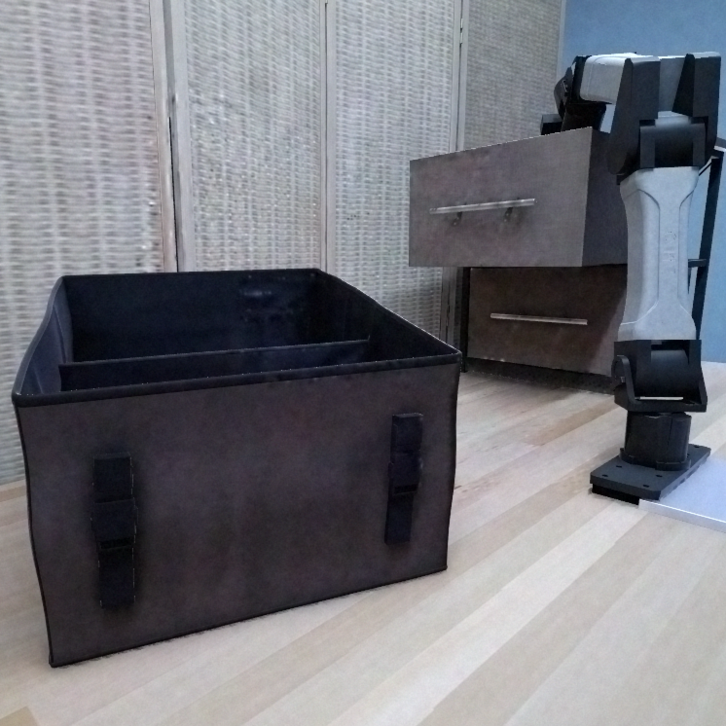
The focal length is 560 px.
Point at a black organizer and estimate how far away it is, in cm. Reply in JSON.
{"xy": [264, 484], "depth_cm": 40.4}
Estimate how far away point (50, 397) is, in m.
0.341
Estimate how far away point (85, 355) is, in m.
0.675
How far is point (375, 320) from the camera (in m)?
0.588
